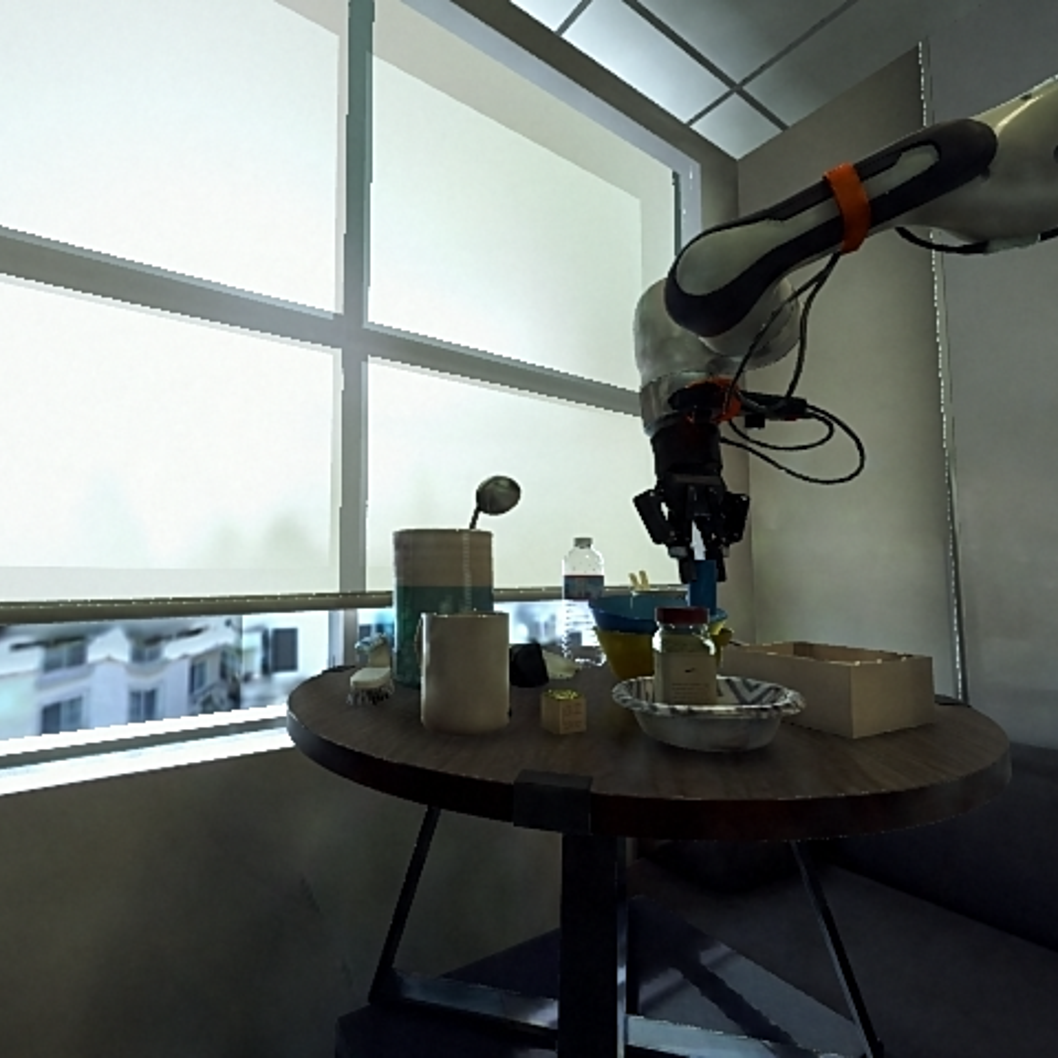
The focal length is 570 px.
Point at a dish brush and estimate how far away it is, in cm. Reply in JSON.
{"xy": [382, 679], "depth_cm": 62.2}
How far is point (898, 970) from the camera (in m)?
1.119
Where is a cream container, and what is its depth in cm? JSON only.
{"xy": [455, 679], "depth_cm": 48.2}
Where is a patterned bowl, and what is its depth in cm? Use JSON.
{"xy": [735, 715], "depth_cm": 41.3}
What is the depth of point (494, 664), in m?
0.491
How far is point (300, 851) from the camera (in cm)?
111.9
